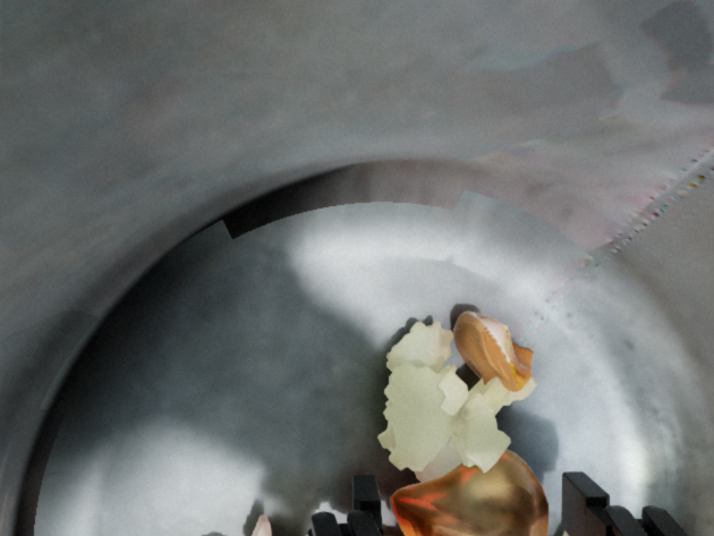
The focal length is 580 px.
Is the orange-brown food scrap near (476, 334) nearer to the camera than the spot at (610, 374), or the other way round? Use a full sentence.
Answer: The spot at (610, 374) and the orange-brown food scrap near (476, 334) differ in depth, and the closer of them is the orange-brown food scrap near (476, 334).
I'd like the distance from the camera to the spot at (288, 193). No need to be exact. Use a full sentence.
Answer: The distance from the camera to the spot at (288, 193) is 18 cm.
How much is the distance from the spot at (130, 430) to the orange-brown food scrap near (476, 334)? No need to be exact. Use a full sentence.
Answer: The direct distance between the spot at (130, 430) and the orange-brown food scrap near (476, 334) works out to 11 cm.
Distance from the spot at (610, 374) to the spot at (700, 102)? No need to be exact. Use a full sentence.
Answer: A string stretched from the spot at (700, 102) to the spot at (610, 374) would measure 14 cm.
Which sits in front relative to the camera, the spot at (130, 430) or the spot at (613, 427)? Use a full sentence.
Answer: Between the spot at (613, 427) and the spot at (130, 430), the nearer to the camera turns out to be the spot at (130, 430).
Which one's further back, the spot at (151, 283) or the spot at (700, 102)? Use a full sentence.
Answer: In this photo, of the spot at (151, 283) and the spot at (700, 102), the more distant one is the spot at (151, 283).
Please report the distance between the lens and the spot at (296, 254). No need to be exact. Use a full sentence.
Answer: The distance from the camera to the spot at (296, 254) is 19 cm.
